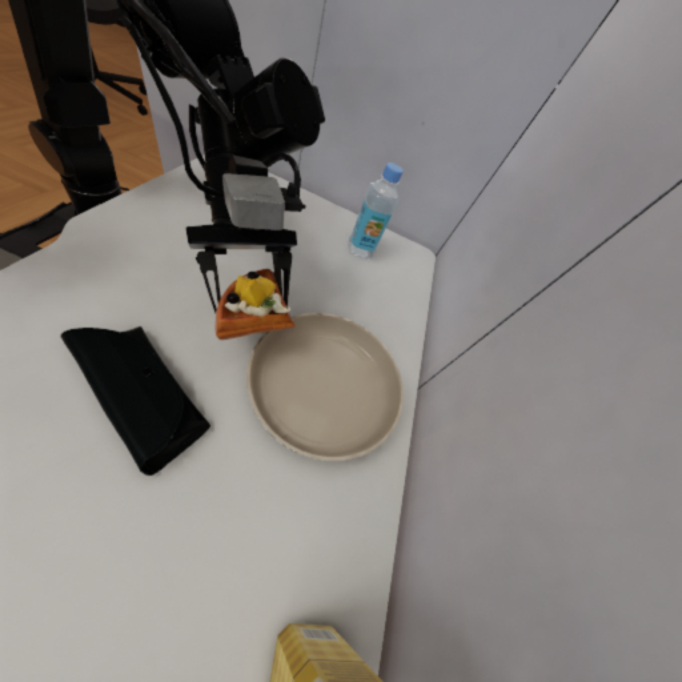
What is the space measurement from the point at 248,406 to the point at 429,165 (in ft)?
1.91

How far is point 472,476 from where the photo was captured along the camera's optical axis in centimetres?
24.5

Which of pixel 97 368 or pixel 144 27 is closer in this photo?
pixel 144 27

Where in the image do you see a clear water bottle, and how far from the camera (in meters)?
[368, 219], 0.497 meters

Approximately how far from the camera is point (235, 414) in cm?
32.1

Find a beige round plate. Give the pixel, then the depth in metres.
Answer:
(353, 374), 0.396 metres

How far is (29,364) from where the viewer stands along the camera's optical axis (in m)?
0.29

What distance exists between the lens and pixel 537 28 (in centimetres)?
39.1

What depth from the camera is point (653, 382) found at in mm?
147

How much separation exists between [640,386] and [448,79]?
56.5cm

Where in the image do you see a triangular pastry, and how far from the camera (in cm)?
(264, 313), 28.9 cm

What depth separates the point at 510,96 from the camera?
44.8cm

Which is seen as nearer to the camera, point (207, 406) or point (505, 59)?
point (207, 406)

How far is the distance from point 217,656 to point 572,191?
1.764 feet

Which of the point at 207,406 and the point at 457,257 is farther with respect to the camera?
the point at 457,257

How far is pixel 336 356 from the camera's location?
1.329ft

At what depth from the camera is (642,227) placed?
0.625 feet

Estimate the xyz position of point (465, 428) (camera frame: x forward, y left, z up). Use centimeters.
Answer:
(28.3, -13.2, -9.2)

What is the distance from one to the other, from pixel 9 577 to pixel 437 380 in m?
0.45

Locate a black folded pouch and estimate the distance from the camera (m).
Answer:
[148, 394], 0.275 m

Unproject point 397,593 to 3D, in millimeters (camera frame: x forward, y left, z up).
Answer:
(274, -58, -259)
